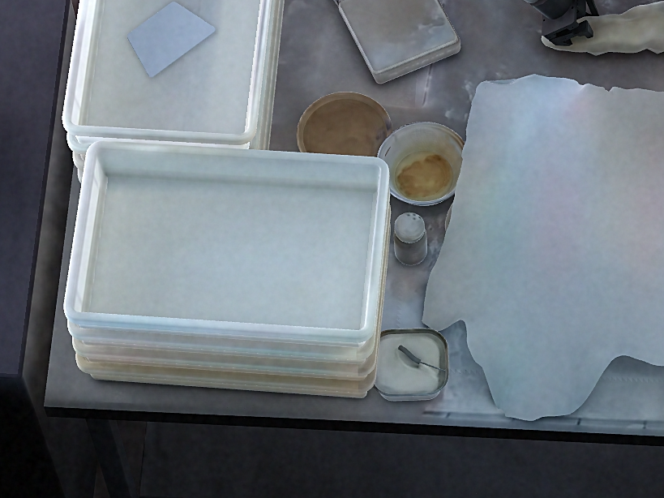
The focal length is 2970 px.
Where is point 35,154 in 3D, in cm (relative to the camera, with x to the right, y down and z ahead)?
(-47.2, -15.0, 472.0)

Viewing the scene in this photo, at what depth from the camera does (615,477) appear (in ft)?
16.661

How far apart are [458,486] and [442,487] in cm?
2.8

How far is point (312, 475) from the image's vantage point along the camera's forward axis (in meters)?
5.107

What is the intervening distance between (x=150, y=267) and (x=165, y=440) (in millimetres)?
729

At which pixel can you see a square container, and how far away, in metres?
(431,346), 4.552 metres

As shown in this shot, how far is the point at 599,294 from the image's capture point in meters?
4.529

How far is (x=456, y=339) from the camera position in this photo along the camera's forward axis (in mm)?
4602

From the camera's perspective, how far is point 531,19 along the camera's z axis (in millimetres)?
4851

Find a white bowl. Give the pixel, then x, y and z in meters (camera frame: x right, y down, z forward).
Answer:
(398,139), at (0.105, -0.174, 4.701)

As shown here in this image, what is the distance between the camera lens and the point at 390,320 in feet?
15.164

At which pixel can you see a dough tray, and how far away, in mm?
(143, 235), 4511 mm

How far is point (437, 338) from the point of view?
455.8 centimetres

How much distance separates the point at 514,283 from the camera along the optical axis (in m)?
4.556

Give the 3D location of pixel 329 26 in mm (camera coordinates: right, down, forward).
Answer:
(-4, -365, 4866)

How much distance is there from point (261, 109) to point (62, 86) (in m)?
0.404

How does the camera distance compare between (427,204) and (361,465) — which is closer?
(427,204)

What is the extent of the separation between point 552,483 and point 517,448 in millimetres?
87

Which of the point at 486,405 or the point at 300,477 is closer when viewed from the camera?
the point at 486,405

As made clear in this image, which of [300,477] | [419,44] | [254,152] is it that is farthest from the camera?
[300,477]
